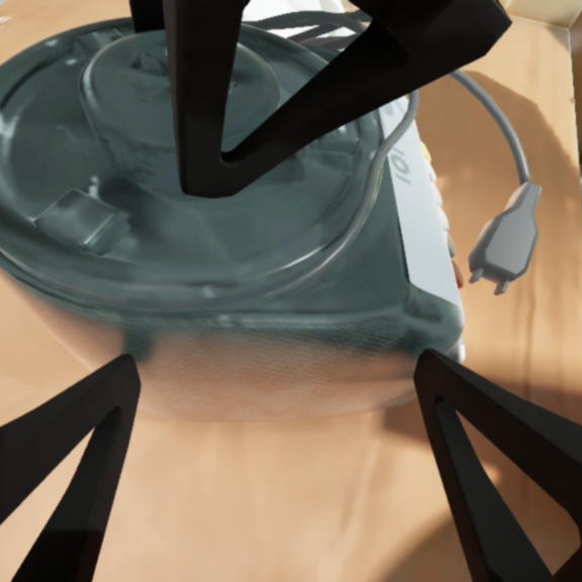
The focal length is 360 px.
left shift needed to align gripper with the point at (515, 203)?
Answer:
No
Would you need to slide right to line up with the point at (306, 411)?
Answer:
Yes
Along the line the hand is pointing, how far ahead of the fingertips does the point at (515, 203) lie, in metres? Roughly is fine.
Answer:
0.04m
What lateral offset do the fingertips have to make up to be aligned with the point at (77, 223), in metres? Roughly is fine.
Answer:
Left 0.05m
